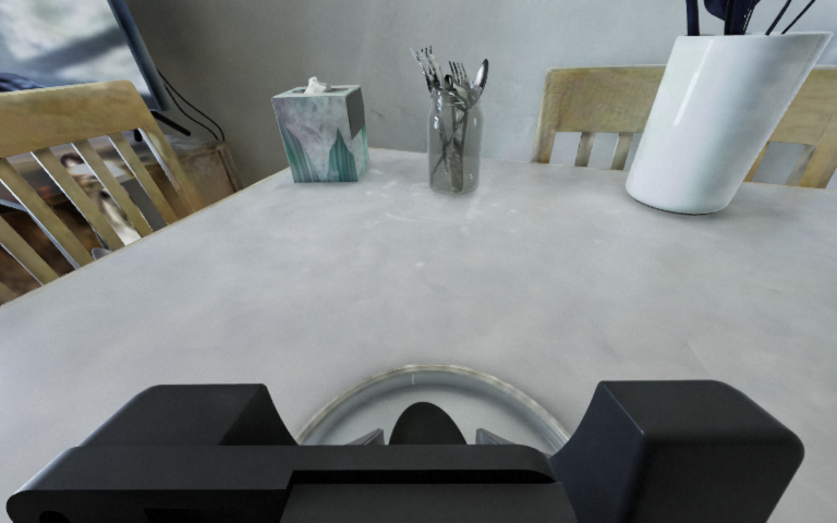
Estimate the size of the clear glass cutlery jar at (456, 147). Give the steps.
Real size: about 13.3 cm
Opposite edges: (456, 91), (456, 195)
Size in the image = 195 - 91 = 104 px
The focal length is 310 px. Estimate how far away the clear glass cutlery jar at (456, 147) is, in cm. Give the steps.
Depth = focal length * real size / size in the image = 310 * 13.3 / 104 = 39.6 cm
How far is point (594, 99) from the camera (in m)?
0.53
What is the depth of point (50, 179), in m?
0.74
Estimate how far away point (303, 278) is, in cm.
31.7
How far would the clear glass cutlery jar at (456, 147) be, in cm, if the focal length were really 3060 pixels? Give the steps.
Depth = focal length * real size / size in the image = 3060 * 13.3 / 104 = 391.3 cm
